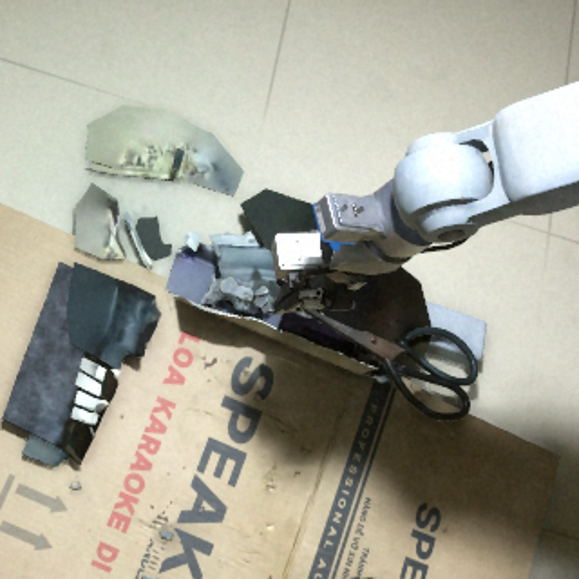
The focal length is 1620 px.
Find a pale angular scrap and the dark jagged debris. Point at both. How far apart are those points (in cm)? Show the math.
Pale angular scrap: at (151, 152), depth ~ 193.7 cm
Dark jagged debris: at (122, 317), depth ~ 181.2 cm
Gap across the image ~ 19.7 cm
Depth gap = 193.7 - 181.2 = 12.5 cm
Straight-line distance = sqrt(gap across the image**2 + depth gap**2) = sqrt(19.7**2 + 12.5**2) = 23.3 cm
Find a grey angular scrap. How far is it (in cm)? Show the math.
Location: (105, 243)
Opposite edges: (75, 220), (118, 220)
Apparent size = 118 - 75 = 43 px
True size ~ 5.2 cm
Depth = focal length * true size / apparent size = 1620 * 5.2 / 43 = 195.9 cm
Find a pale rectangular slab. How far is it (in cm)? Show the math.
Location: (460, 328)
Opposite edges: (430, 302), (484, 343)
Apparent size = sqrt((484 - 430)**2 + (343 - 302)**2) = 68 px
True size ~ 8.1 cm
Depth = focal length * true size / apparent size = 1620 * 8.1 / 68 = 193.0 cm
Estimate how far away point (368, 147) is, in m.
2.032
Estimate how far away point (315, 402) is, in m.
1.860
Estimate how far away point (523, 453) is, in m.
1.905
